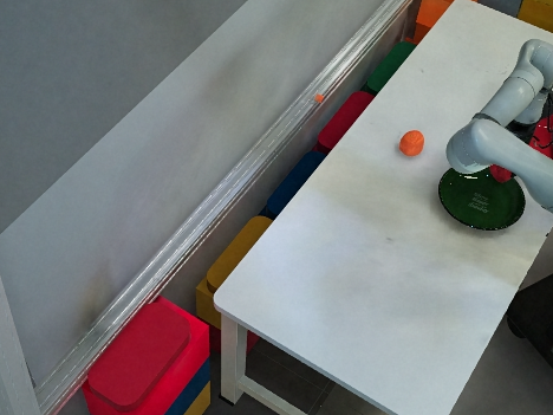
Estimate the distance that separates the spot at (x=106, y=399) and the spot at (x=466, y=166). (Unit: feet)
3.1 feet
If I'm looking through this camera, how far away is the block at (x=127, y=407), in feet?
6.1 feet
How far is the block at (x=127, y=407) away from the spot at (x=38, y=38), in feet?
3.0 feet
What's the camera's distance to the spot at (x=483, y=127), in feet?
5.3 feet
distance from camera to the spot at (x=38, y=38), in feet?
4.2 feet
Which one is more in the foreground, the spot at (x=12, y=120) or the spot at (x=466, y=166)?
the spot at (x=12, y=120)
